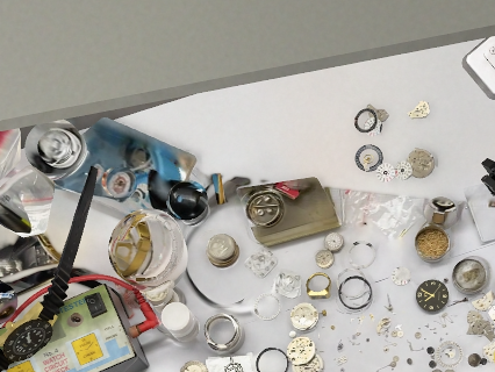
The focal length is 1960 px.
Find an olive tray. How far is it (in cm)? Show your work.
Location: (281, 216)
Edges: (247, 218), (328, 197)
Size in the image = √((328 - 247)² + (218 - 197)²) = 84 px
Physical size ≈ 7.6 cm
Distance = focal length × physical size / size in the image = 1960 × 7.6 / 84 = 177.3 cm
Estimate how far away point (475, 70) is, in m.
1.48
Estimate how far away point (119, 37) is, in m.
1.28
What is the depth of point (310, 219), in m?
1.78
